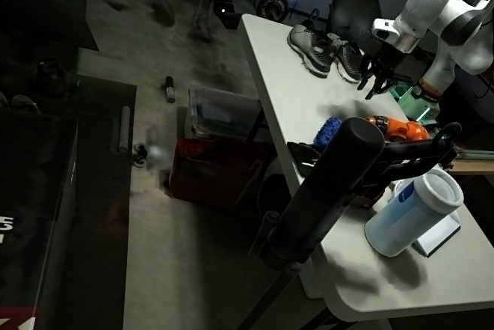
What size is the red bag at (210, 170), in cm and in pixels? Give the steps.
Real size ≈ 37.4 cm
Edges: (173, 161), (251, 180)
Size in the image = √((251 − 173)² + (180 − 161)²) = 80 px
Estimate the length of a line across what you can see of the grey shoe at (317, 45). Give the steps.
Real size ≈ 11.6 cm
Edges: (303, 57), (328, 37)
Size in the image = √((328 − 303)² + (57 − 37)²) = 32 px
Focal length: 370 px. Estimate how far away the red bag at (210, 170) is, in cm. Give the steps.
Distance from the camera = focal length × real size ÷ size in the image = 370 × 37.4 ÷ 80 = 173.0 cm
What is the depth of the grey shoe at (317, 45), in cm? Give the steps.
Distance from the camera = focal length × real size ÷ size in the image = 370 × 11.6 ÷ 32 = 134.1 cm
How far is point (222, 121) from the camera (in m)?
1.95
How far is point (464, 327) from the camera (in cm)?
201.5
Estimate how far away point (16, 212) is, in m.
0.97
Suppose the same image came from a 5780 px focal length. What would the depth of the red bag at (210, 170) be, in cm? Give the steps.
Distance from the camera = focal length × real size ÷ size in the image = 5780 × 37.4 ÷ 80 = 2702.2 cm
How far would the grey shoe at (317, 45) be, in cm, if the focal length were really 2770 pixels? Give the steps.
Distance from the camera = focal length × real size ÷ size in the image = 2770 × 11.6 ÷ 32 = 1004.1 cm
